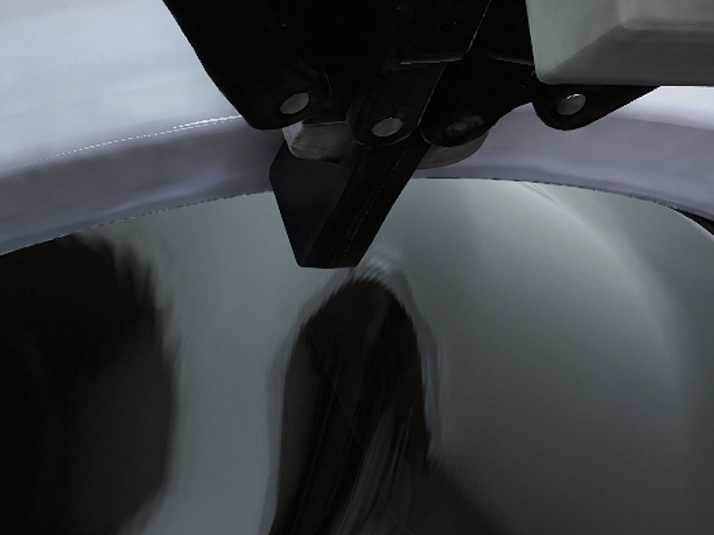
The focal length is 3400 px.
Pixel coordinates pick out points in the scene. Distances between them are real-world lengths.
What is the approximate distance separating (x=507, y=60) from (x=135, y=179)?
0.079 meters

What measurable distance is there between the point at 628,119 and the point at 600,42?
0.763 ft

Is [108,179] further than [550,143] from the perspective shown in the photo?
No

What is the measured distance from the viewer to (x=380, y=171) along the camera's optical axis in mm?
555

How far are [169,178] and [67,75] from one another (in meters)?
0.025

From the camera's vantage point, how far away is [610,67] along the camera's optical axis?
0.388 m

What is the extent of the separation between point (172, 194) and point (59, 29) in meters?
0.034

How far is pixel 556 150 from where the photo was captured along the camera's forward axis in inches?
24.12

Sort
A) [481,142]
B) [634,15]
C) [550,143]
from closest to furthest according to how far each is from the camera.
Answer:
[634,15]
[481,142]
[550,143]

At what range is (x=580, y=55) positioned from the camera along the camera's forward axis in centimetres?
38.4

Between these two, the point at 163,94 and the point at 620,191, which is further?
the point at 620,191

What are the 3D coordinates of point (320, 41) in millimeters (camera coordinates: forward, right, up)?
(529, -6, 35)

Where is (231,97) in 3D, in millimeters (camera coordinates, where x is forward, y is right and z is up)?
(523, -19, 26)

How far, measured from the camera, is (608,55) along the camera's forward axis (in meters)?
0.384

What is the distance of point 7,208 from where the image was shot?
0.567 metres

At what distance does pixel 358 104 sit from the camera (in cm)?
53.6

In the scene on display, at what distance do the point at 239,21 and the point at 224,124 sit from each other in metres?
0.068

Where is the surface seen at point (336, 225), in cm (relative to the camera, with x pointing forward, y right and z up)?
(56.5, -0.3, 0.7)

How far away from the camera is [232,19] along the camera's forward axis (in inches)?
19.89

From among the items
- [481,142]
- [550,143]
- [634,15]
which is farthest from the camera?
[550,143]

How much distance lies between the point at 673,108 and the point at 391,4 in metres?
0.111

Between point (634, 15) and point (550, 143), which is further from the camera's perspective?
point (550, 143)

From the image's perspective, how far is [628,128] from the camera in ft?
2.015
